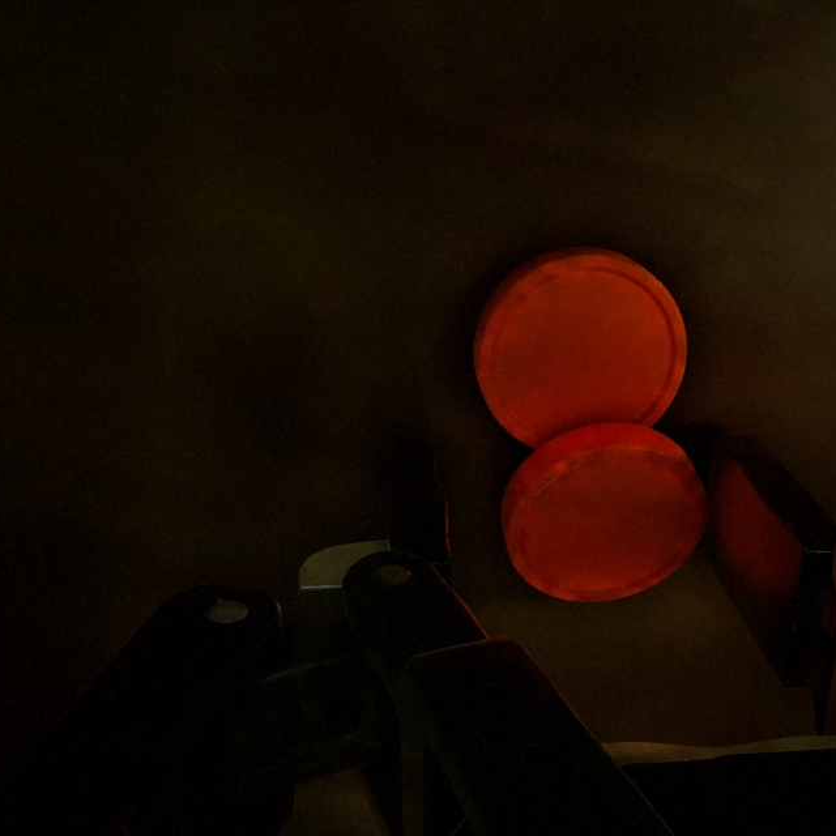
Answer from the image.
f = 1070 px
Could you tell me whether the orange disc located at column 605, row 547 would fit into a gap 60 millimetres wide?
Yes
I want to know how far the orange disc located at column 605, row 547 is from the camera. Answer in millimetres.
168
